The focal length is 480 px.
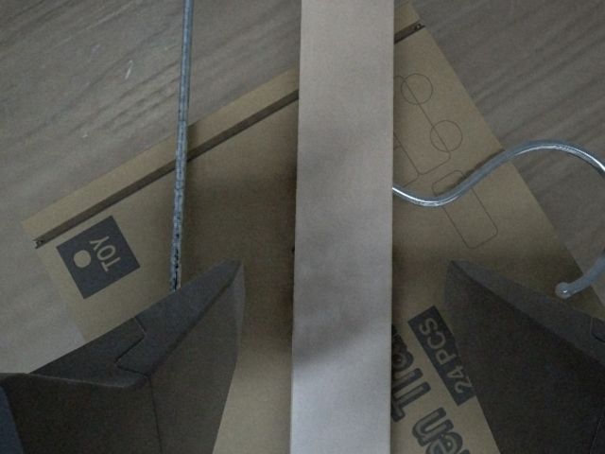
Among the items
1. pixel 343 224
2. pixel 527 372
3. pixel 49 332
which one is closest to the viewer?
pixel 527 372

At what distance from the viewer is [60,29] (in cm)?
22.1

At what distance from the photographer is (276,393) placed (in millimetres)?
145

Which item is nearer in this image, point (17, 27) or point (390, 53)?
point (390, 53)

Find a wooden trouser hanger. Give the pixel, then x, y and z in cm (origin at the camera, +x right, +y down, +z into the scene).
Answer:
(327, 295), at (0.7, 2.0, 13.6)

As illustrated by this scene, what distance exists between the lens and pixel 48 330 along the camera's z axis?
209mm

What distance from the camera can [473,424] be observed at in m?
0.14

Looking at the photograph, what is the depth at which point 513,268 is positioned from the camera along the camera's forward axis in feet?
0.49

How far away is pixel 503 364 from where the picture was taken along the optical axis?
8.2 cm

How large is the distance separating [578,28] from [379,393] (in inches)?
7.72

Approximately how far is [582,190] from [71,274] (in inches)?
8.33

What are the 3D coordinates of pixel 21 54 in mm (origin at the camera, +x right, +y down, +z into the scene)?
(-130, -80, 220)

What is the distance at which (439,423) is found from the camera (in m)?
0.14

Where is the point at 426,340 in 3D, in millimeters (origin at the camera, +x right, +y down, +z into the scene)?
(38, 35, 147)

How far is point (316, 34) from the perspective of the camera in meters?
0.14

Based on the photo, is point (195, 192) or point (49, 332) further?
point (49, 332)

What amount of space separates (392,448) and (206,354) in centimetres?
9.1
